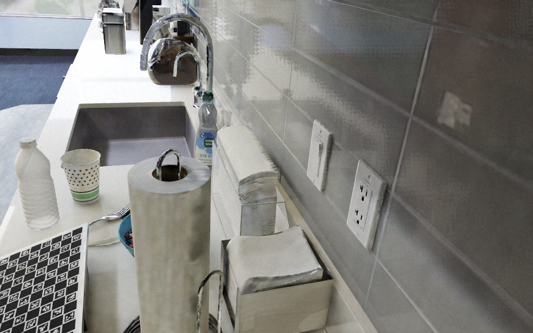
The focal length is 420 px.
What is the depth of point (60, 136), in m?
1.347
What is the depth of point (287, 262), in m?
0.688
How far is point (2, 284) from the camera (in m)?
0.724
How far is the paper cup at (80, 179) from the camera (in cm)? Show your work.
Real size ≈ 13.4 cm
Edge pixels: (80, 149), (80, 204)
Size in pixels = 204 - 149 = 55 px
Depth = focal length * real size / size in pixels = 420 * 13.4 / 55 = 102.3 cm
